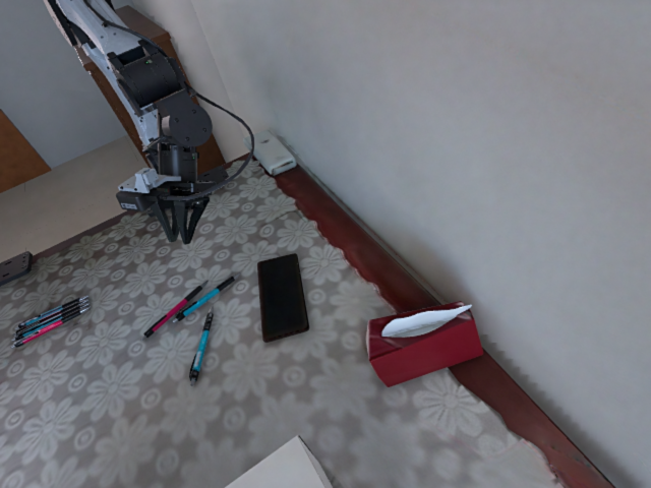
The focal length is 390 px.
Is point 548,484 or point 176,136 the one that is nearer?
point 548,484

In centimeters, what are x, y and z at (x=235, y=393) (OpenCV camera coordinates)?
(-12.7, 21.2, 55.1)

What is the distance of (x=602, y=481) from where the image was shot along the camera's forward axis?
0.404m

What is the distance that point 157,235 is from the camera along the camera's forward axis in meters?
0.843

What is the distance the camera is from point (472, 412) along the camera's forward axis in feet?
1.553

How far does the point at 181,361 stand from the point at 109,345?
0.150 m

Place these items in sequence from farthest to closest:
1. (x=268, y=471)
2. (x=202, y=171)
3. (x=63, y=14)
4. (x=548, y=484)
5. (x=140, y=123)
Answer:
(x=202, y=171)
(x=140, y=123)
(x=63, y=14)
(x=548, y=484)
(x=268, y=471)

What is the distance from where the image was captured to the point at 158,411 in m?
0.557

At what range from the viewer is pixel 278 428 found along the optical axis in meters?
0.506

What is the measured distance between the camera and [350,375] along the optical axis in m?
0.536

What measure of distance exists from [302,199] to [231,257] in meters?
0.197

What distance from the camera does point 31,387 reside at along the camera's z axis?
2.066ft

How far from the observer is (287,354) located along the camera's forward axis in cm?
57.9

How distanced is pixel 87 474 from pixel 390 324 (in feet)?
1.461

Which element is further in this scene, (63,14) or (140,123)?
(140,123)

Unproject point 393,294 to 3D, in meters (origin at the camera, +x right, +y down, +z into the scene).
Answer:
(0.107, 0.080, 0.617)

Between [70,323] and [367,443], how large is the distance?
57.7 cm

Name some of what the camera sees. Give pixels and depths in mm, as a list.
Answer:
- red pen [157, 324]: 653 mm
- black phone [283, 309]: 627 mm
- white rounded box [270, 156]: 930 mm
- red tissue box [391, 367]: 486 mm
